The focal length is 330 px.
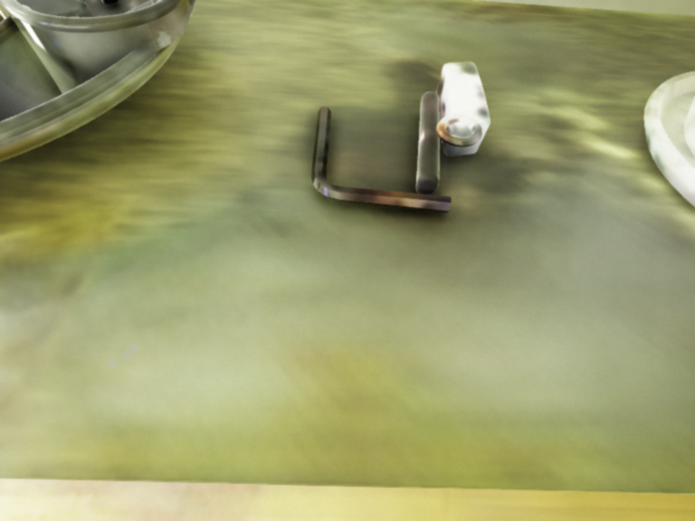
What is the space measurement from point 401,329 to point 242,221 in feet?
0.273

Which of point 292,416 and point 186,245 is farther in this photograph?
point 186,245

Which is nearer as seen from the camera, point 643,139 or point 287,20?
point 643,139

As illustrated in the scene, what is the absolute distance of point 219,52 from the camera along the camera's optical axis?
8.68 inches

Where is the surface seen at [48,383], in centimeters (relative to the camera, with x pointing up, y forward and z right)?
(-4.0, 10.9, -9.8)

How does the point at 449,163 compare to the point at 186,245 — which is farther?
the point at 449,163

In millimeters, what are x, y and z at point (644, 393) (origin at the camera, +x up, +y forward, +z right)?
(-47, 117, 105)

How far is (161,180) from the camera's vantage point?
0.520 feet

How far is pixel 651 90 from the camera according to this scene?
0.223 m

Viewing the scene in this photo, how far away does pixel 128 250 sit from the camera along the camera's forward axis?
5.40 inches

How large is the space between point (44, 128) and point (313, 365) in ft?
0.444

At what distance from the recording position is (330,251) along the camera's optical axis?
0.465 ft

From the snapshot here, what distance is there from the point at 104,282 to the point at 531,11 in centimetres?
36.4

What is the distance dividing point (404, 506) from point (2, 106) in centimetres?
86.4

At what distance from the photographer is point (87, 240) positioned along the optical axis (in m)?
0.139

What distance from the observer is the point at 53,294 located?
0.125 metres

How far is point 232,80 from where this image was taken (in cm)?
20.5
